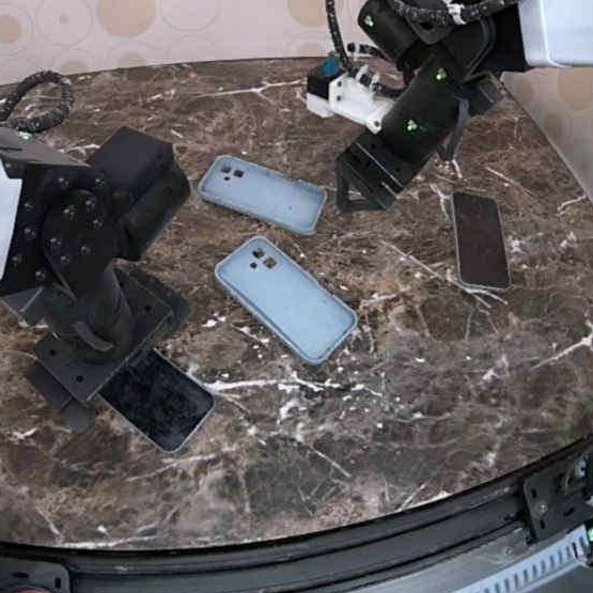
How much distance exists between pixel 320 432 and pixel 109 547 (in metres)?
0.218

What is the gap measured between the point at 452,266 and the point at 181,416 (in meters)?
0.347

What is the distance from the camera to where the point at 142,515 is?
0.346 metres

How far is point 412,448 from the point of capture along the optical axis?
15.96 inches

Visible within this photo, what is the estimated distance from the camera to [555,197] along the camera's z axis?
599mm

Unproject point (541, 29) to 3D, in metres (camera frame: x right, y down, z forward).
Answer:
(0.158, -0.153, 0.210)

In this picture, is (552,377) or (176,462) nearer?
(176,462)

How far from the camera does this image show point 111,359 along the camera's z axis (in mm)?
299

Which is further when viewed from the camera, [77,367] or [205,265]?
[205,265]

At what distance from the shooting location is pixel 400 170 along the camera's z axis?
0.384 m

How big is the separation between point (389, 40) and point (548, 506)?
460mm

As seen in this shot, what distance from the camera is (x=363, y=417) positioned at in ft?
1.366

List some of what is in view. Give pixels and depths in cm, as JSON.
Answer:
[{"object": "black phone", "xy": [477, 209], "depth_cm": 55.1}, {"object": "light blue phone case", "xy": [303, 211], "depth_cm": 52.7}]

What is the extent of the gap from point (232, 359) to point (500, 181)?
463 mm

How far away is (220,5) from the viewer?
2.042ft

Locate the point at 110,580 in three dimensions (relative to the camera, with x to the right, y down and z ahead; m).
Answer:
(-0.148, 0.258, 0.312)

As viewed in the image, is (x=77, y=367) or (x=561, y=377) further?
(x=561, y=377)

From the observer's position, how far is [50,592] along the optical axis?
27.4 cm
